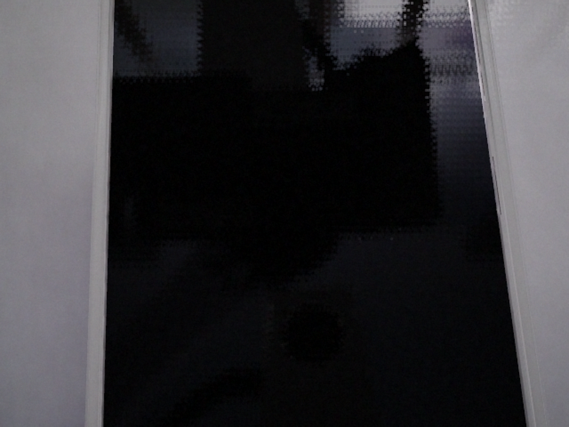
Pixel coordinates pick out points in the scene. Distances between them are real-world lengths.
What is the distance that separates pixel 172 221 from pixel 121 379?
0.028 metres

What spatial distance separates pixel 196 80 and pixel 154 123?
0.011 meters

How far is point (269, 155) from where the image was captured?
0.326 feet

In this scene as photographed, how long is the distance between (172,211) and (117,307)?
1.9 cm

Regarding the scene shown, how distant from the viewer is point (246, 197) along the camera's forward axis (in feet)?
0.321

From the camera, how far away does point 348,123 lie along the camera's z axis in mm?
100

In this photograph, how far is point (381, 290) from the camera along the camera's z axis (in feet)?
0.306

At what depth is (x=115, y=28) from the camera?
0.106 m

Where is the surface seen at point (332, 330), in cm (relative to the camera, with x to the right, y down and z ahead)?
(0.8, 2.0, 9.2)

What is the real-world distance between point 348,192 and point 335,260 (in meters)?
0.012

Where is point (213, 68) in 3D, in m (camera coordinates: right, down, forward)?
(-0.013, -0.028, 0.104)

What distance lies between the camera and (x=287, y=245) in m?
0.096

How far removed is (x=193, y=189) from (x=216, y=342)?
0.089ft

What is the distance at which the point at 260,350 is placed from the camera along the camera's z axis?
0.092 metres

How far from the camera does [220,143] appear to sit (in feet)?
0.329

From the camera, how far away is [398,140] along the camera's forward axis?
9.9 cm

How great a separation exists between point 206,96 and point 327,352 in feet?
0.169

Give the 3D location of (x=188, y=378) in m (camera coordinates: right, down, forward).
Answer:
(-0.016, 0.028, 0.091)
